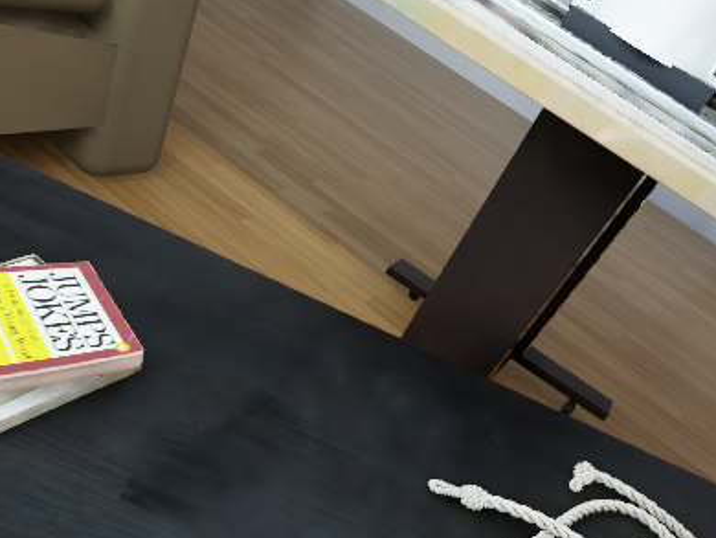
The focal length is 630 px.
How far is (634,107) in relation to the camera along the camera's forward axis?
2.207ft

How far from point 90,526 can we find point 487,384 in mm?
435

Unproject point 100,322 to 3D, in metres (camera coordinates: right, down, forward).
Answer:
(-0.189, 0.041, 0.466)

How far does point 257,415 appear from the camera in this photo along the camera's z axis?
0.512m

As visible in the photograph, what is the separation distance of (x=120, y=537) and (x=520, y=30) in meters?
0.621

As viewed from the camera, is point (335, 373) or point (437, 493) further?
point (335, 373)

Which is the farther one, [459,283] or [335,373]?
[459,283]

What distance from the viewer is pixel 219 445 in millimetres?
472

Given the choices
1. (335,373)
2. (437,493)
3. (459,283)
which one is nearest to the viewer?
(437,493)

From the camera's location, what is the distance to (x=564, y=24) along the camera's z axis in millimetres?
701

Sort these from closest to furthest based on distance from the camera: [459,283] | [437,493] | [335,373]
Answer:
[437,493], [335,373], [459,283]

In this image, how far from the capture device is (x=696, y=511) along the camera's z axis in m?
0.657

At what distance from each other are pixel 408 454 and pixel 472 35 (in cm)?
43.2

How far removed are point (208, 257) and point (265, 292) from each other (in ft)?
0.226

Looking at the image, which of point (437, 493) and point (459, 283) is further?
point (459, 283)

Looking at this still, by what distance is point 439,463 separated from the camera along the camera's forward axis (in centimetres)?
55.4

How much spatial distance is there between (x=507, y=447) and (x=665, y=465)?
23.1 centimetres

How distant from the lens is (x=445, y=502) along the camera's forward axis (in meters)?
0.519

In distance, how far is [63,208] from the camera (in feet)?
2.053

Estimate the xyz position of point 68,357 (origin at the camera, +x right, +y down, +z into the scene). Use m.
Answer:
(-0.196, 0.061, 0.428)

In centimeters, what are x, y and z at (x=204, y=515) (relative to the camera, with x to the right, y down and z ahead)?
(-10.5, 17.0, 41.9)

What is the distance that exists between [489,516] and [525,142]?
500mm

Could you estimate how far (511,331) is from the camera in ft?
2.993
